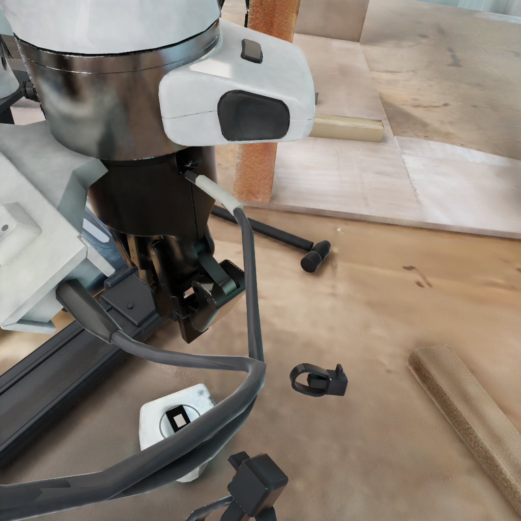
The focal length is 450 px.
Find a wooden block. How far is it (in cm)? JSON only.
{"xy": [345, 132], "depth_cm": 80.2}
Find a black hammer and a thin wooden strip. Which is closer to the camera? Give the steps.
Black hammer: at (318, 254), depth: about 55.4 cm
Thin wooden strip: at (460, 398), depth: about 41.8 cm
Depths: 41.8 < 55.4
Answer: thin wooden strip
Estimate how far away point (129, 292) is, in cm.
45.1
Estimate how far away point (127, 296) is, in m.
0.447
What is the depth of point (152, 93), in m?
0.179
